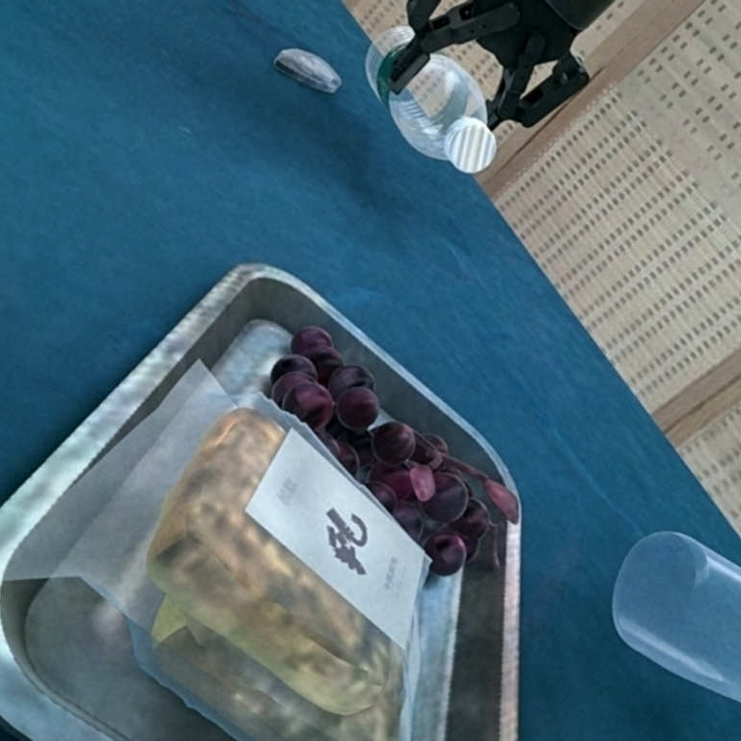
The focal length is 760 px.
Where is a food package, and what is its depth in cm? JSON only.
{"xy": [209, 583], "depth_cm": 18.6}
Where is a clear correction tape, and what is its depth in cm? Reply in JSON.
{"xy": [324, 80], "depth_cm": 67.2}
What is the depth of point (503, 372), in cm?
55.3
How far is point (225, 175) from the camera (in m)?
0.443
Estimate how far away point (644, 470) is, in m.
0.640
